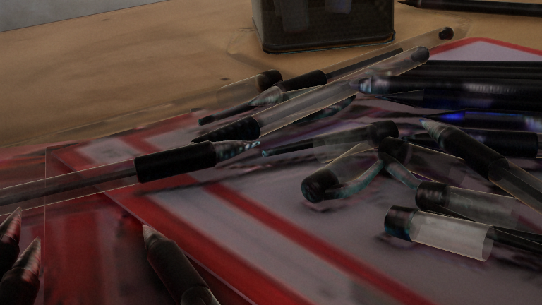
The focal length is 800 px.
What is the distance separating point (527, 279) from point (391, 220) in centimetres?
3.7

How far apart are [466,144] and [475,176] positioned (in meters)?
0.02

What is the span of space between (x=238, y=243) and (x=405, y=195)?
0.06 metres

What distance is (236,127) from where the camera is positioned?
268 millimetres

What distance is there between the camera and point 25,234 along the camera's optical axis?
0.24m

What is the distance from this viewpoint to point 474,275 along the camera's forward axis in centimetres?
20.2

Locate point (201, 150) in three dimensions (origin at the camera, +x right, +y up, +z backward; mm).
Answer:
(-22, 1, -249)

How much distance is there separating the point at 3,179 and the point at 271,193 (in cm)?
10.2

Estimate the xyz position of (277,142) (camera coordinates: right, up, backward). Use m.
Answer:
(0.002, 0.003, -0.283)

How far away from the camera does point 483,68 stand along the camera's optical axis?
32.3cm

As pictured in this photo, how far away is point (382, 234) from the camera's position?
8.74 inches

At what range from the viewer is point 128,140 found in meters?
0.29

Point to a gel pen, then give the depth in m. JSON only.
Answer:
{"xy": [176, 271], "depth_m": 0.193}

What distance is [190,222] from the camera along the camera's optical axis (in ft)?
0.76

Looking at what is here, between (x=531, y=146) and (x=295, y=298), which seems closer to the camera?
(x=295, y=298)

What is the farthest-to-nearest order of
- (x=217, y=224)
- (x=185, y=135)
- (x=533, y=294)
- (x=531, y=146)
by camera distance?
1. (x=185, y=135)
2. (x=531, y=146)
3. (x=217, y=224)
4. (x=533, y=294)

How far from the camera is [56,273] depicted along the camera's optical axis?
21.5 cm

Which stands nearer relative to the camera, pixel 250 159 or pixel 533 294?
pixel 533 294

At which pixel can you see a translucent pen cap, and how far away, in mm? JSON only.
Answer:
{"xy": [348, 166], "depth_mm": 240}
